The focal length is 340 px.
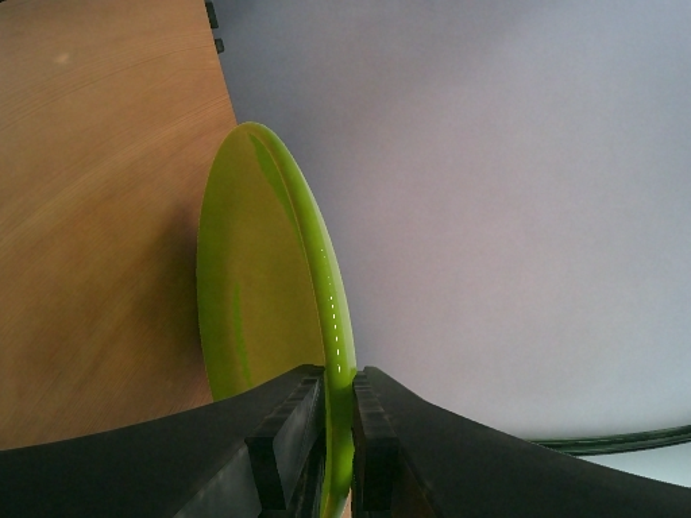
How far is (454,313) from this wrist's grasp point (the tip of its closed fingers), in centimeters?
30.6

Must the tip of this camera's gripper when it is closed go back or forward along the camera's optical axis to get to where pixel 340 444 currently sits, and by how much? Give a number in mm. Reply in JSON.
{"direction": "back", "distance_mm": 20}

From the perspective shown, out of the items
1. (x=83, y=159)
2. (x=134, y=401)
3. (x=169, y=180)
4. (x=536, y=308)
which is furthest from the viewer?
(x=536, y=308)

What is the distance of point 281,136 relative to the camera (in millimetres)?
286

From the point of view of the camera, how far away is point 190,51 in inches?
5.93

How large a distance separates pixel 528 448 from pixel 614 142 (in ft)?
0.926

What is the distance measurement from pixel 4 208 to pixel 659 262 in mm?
461

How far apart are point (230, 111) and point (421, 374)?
39.7 centimetres

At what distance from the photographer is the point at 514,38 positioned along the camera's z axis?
0.179 metres

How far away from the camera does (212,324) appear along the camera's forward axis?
0.566ft

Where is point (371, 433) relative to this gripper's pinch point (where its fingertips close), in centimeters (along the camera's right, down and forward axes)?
(0.4, -1.5, -4.6)

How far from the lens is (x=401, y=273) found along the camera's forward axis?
1.118ft

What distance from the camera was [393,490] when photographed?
2.7 centimetres

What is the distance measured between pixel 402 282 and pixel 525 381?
23.5cm

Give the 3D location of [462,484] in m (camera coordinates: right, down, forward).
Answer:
(0.008, 0.015, 0.018)

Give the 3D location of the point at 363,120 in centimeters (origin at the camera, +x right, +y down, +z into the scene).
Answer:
(1.5, -11.2, 25.6)

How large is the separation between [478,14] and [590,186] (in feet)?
0.534

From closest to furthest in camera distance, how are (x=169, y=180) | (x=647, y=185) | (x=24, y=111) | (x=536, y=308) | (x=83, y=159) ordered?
(x=24, y=111) < (x=83, y=159) < (x=169, y=180) < (x=647, y=185) < (x=536, y=308)

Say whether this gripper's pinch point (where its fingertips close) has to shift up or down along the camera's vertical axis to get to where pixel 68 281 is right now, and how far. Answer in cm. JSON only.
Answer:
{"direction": "up", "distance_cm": 2.1}

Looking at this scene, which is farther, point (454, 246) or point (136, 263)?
point (454, 246)

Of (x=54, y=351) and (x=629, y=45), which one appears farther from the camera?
(x=629, y=45)

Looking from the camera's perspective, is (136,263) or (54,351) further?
(136,263)

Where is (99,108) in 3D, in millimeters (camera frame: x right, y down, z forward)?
(-106, -65, 107)

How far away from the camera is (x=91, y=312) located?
0.369 feet

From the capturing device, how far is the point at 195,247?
0.570 feet

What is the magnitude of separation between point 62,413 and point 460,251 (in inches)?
12.42

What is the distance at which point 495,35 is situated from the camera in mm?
183
